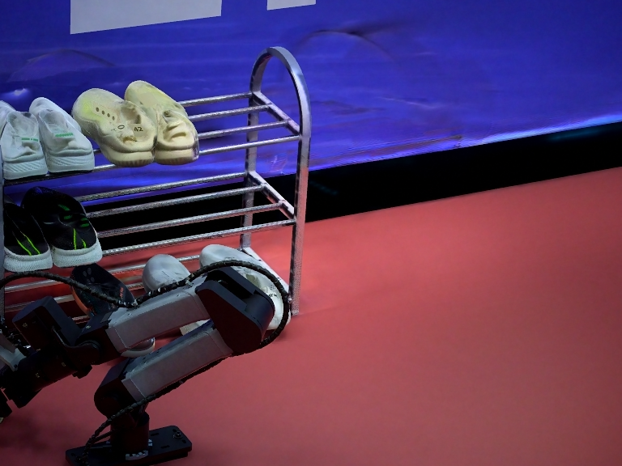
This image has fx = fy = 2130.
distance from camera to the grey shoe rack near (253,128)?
12.3 ft

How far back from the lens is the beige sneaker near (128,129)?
11.8 ft

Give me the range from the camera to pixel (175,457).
11.3 ft

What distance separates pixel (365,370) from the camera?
12.3 ft

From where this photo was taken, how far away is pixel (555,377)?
12.3 ft

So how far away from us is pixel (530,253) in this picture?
13.7 ft

